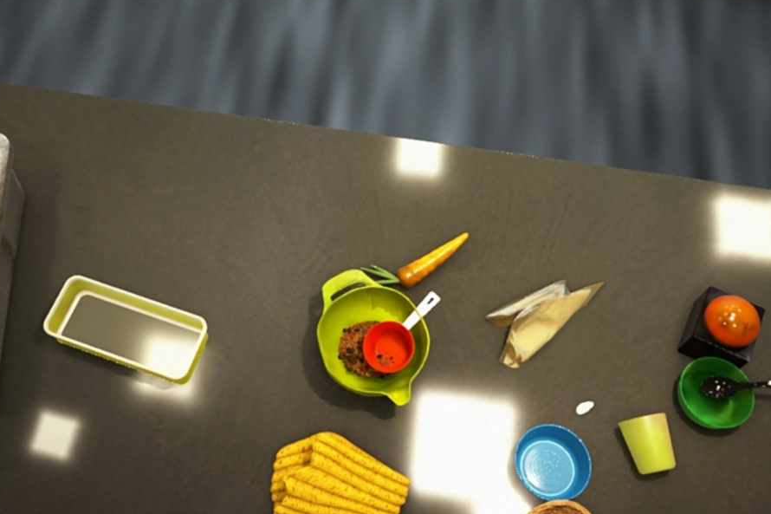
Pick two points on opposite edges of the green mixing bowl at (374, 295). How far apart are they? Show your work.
Physical size ≈ 18.9 cm
Opposite edges: (321, 316), (426, 359)
Apparent size = √((426 - 321)² + (359 - 316)²) = 113 px
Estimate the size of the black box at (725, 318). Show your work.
Physical size ≈ 11.0 cm
Opposite edges: (712, 356), (734, 295)
Apparent size = √((734 - 712)² + (356 - 295)²) = 65 px
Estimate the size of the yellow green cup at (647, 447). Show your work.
Physical size ≈ 8.5 cm
Opposite edges: (641, 417), (652, 472)
Apparent size = √((652 - 641)² + (472 - 417)²) = 56 px
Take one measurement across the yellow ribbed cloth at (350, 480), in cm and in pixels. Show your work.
Physical size ≈ 22.6 cm
Opposite edges: (271, 478), (410, 482)
Apparent size = √((410 - 271)² + (482 - 478)²) = 139 px
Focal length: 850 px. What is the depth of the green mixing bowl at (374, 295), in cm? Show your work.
Distance = focal length · physical size / apparent size = 850 · 18.9 / 113 = 142.2 cm
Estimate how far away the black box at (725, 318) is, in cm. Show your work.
Distance = focal length · physical size / apparent size = 850 · 11.0 / 65 = 143.8 cm
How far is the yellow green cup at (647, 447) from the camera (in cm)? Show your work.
Distance = focal length · physical size / apparent size = 850 · 8.5 / 56 = 129.0 cm
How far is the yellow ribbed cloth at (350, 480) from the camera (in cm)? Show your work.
Distance = focal length · physical size / apparent size = 850 · 22.6 / 139 = 138.2 cm
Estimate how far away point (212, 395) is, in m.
1.453
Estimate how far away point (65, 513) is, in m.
1.365
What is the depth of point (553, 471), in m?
1.379
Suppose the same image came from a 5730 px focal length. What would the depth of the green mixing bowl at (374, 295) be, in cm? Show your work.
Distance = focal length · physical size / apparent size = 5730 · 18.9 / 113 = 958.4 cm
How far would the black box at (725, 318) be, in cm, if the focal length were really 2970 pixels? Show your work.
Distance = focal length · physical size / apparent size = 2970 · 11.0 / 65 = 502.6 cm
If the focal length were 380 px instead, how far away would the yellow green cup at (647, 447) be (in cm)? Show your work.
Distance = focal length · physical size / apparent size = 380 · 8.5 / 56 = 57.7 cm
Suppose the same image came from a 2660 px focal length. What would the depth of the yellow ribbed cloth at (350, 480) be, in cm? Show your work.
Distance = focal length · physical size / apparent size = 2660 · 22.6 / 139 = 432.5 cm
